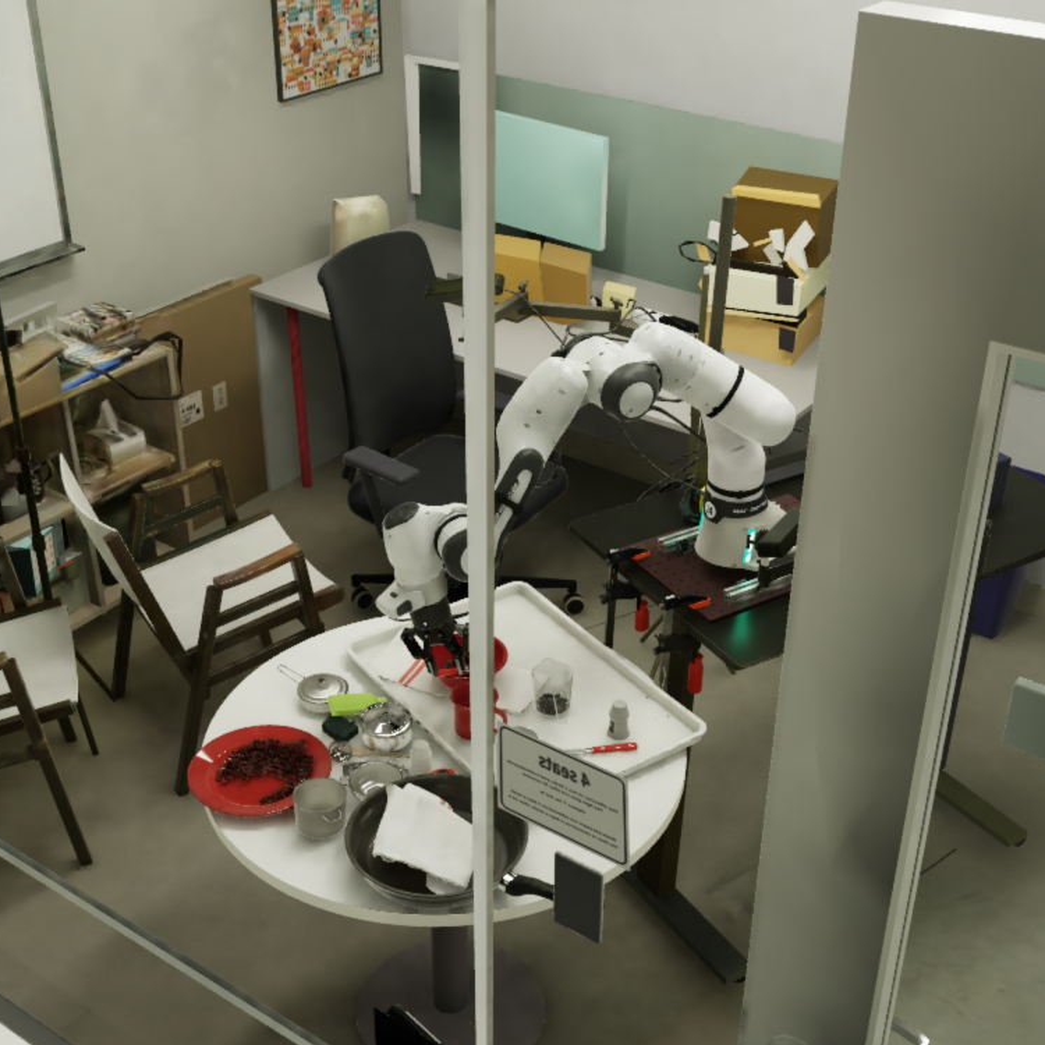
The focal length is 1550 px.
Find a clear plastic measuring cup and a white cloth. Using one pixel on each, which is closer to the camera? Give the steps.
Clear plastic measuring cup: pixel (549, 684), depth: about 295.3 cm
White cloth: pixel (424, 831), depth: about 259.7 cm
Depths: 259.7 < 295.3
Closer to the camera: white cloth
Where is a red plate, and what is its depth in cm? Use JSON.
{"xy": [231, 792], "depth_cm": 280.5}
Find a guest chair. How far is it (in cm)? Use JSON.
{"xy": [34, 656], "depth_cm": 371.0}
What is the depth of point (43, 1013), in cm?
328.8
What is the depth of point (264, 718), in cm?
299.7
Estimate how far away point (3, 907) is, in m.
3.554
